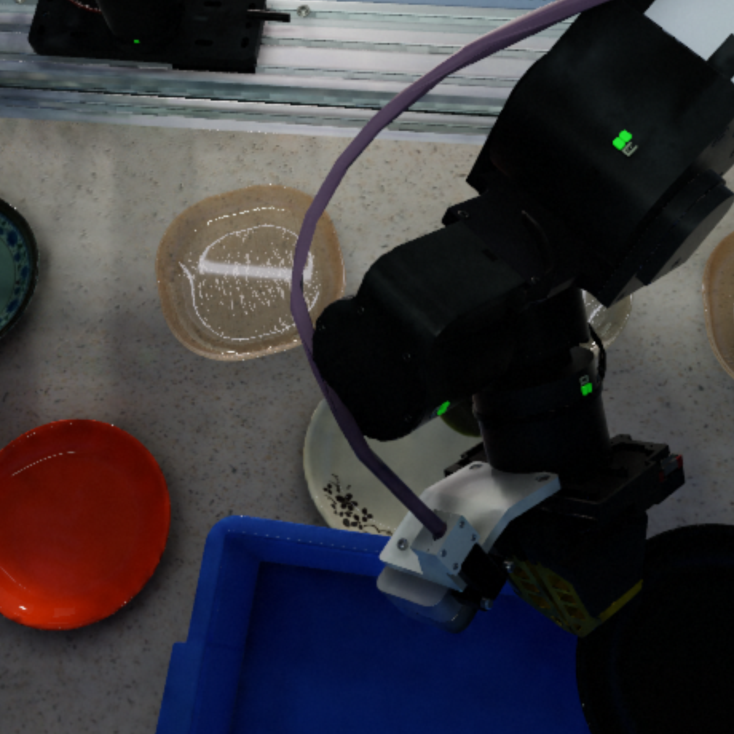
how far behind the black plate at (714,714), depth-wise, is point (230,414), in mm? Digits only.
=> 204
As seen in the photo, which lies farther from the camera: point (42,193) or point (55,733)?
=> point (42,193)
How far is the orange plate at (94,530) beyond point (246,530) as seen from the camera, in mm? Digits only.
=> 102
i need the depth for point (490,528)
Use mm. Digits only.
=> 330
For this image, determine the depth of point (264,471). Use mm. Digits only.
=> 588
Determine whether point (5,559) is located at a distance greater than 1100 mm from the camera.
=> No.
What's the distance between point (490,528) and the black plate at (714,714), in mm? Digits only.
=> 182
